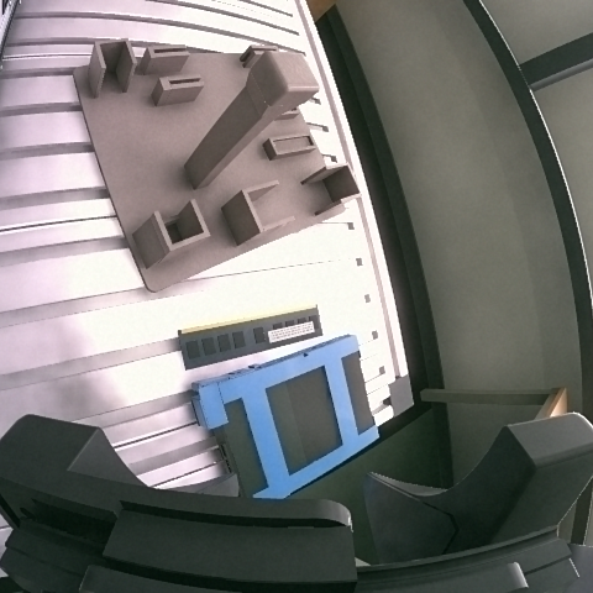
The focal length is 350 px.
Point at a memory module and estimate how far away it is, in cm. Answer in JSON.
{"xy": [258, 332], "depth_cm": 28.2}
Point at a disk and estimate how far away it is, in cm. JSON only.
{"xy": [282, 412], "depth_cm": 26.2}
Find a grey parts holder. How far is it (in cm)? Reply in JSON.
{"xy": [240, 185], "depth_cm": 28.9}
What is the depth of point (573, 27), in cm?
78.1
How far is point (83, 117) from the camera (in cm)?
21.6
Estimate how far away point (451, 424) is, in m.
1.637
